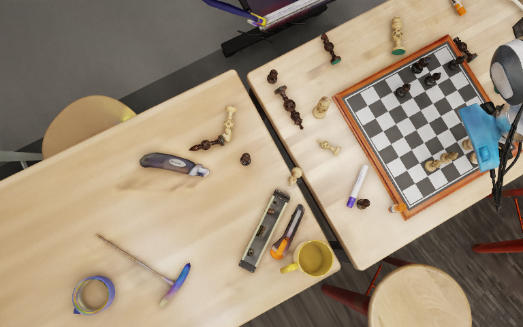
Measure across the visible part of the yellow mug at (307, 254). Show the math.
Actual size ≈ 7.8 cm
Opposite edges: (305, 274), (309, 240)
Size in the image = √((309 − 305)² + (274 − 240)²) = 34 px
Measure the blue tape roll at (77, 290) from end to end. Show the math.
Actual size ≈ 9.7 cm
Opposite edges: (72, 295), (115, 295)
Size in the image = 115 − 72 = 43 px
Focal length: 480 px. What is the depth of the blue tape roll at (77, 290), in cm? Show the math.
Depth = focal length × actual size / size in the image = 480 × 9.7 / 43 = 108.3 cm
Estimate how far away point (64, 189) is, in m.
1.215
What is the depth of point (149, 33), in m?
2.309
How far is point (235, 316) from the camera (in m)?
1.190
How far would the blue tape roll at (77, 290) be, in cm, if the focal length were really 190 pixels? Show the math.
Depth = focal length × actual size / size in the image = 190 × 9.7 / 43 = 42.9 cm
